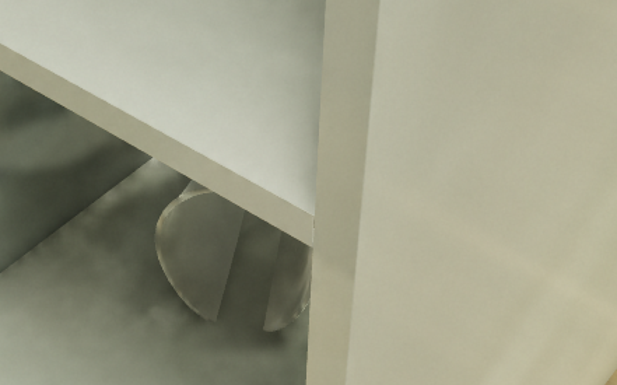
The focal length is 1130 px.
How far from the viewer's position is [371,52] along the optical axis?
21.9 centimetres

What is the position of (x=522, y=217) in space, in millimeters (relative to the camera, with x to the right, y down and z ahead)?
(65, 8, 351)

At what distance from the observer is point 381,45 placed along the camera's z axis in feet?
0.718

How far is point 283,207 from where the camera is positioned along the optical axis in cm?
26.4

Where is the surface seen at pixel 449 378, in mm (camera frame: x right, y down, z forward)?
(45, 59, 366)

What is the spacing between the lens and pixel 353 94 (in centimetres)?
22.8

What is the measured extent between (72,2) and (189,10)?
0.034 meters

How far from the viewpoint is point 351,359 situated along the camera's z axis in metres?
0.284

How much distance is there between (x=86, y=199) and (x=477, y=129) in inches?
17.05

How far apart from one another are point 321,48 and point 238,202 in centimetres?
5.6

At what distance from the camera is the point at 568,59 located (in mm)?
318

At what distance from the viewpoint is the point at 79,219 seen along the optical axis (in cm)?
67.5

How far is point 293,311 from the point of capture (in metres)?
0.611

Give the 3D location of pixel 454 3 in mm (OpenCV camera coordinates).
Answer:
(30, -39, 238)

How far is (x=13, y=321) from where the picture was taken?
0.615 meters
